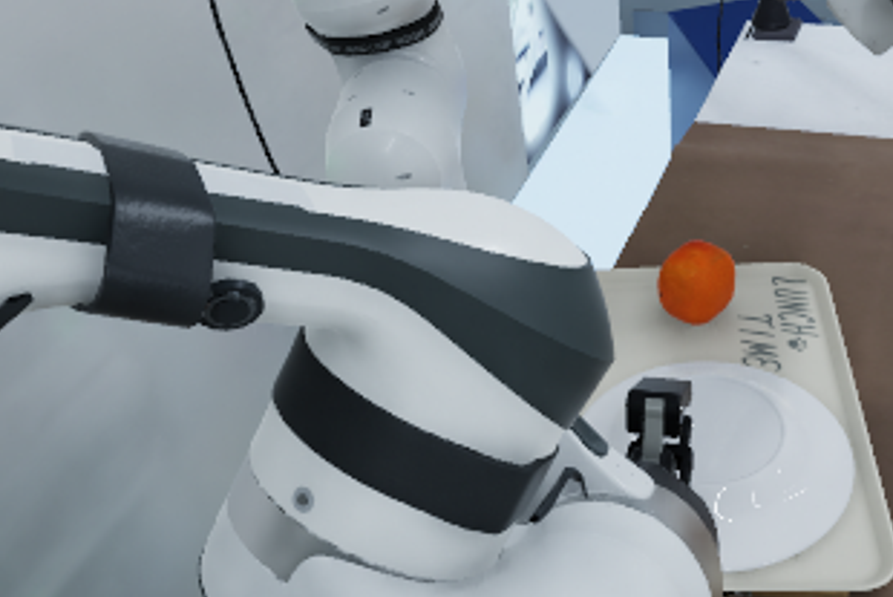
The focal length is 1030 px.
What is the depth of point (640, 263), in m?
1.08
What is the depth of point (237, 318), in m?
0.28
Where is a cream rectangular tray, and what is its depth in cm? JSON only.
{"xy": [796, 312], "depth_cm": 95.6}
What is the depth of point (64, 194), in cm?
24.7
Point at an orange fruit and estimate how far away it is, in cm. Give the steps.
Location: (695, 275)
Endpoints: (668, 311), (725, 253)
Size in pixels = √((725 - 668)² + (311 - 253)²) = 81 px
Real size ≈ 7.3 cm
Distance from the camera = focal length × real size / size in pixels = 1030 × 7.3 / 81 = 92.8 cm
